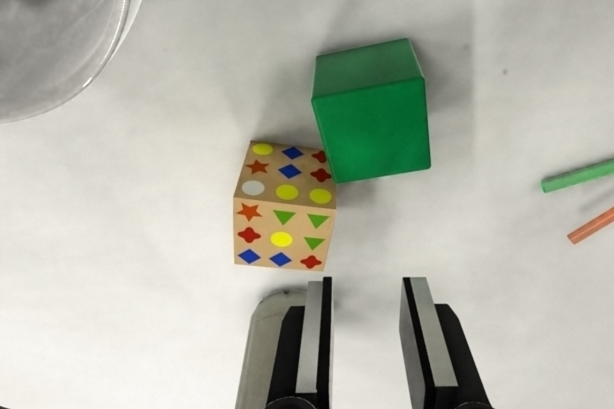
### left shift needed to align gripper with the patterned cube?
yes

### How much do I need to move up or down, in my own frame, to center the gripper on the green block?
up: 26 mm

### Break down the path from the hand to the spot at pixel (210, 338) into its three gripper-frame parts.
left: 138 mm, down: 219 mm, forward: 200 mm

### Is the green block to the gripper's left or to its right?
right

